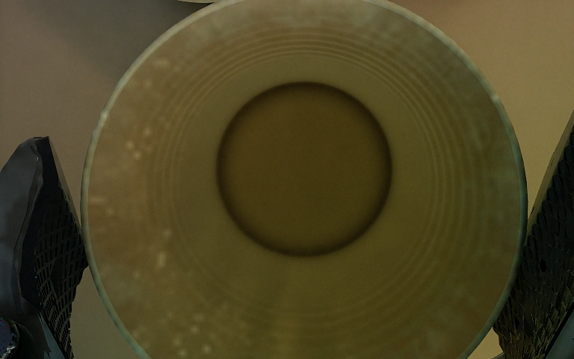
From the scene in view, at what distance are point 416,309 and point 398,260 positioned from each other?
26 millimetres

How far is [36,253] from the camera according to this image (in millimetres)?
99

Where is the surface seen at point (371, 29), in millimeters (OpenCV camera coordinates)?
(16, -28, 126)

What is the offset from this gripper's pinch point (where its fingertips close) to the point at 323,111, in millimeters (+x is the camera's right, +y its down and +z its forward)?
(8, -11, 69)

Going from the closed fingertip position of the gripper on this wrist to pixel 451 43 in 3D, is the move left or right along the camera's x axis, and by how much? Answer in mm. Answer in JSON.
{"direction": "right", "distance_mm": 24}

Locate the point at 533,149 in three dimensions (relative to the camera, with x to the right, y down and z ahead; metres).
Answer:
(0.084, -0.010, 0.231)

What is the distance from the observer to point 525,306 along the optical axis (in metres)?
0.117

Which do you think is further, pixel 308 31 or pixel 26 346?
pixel 308 31

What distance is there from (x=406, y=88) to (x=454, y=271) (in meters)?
0.041

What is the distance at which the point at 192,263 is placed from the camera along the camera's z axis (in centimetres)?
15.8

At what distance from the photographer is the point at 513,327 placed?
0.124 meters

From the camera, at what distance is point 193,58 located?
0.130 m

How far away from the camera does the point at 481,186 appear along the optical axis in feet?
0.430

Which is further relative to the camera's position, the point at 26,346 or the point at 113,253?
the point at 113,253

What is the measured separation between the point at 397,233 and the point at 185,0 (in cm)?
8.8

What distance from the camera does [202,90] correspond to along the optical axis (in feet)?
0.501

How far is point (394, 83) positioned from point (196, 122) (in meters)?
0.049

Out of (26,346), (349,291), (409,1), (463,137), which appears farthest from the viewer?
(409,1)

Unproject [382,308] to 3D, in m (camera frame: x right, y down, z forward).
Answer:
(0.022, 0.029, 0.153)

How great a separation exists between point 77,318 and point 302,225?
0.096 metres

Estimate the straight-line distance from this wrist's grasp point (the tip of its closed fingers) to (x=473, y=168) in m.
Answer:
0.035

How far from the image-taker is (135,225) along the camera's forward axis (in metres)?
0.137

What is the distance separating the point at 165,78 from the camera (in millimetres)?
128

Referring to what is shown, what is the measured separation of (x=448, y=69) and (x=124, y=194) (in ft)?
0.217

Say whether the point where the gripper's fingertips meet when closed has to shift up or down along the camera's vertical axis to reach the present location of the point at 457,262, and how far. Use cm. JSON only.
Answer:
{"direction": "down", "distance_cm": 2.6}

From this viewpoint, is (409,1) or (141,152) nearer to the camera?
(141,152)

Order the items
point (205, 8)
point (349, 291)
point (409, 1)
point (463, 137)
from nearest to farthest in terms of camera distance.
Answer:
1. point (205, 8)
2. point (463, 137)
3. point (349, 291)
4. point (409, 1)
